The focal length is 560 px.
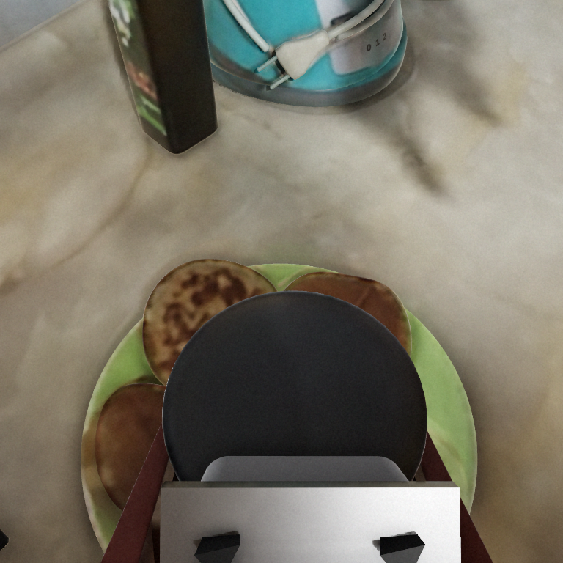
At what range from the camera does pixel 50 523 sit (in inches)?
11.11

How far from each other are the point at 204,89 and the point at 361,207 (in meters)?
0.139

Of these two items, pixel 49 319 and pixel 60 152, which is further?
pixel 60 152

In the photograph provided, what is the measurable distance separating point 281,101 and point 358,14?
3.44 inches

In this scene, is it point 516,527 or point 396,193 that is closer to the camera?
point 516,527

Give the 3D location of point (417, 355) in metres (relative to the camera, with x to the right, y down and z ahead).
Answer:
(0.076, 0.041, 0.313)

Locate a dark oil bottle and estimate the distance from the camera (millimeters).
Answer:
(151, 28), 338 millimeters

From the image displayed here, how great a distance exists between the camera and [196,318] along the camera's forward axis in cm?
32.0

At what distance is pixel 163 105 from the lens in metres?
0.385

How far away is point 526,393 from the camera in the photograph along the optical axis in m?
0.320

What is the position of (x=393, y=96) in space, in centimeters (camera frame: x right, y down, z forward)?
(9.2, -15.2, 46.4)

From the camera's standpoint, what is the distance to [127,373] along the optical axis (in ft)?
1.008

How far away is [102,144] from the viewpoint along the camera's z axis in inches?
17.04

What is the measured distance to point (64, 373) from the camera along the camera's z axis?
0.327 meters

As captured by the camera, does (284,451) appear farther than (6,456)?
No

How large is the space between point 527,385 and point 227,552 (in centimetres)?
31.2

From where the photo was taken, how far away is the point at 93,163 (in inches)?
16.60
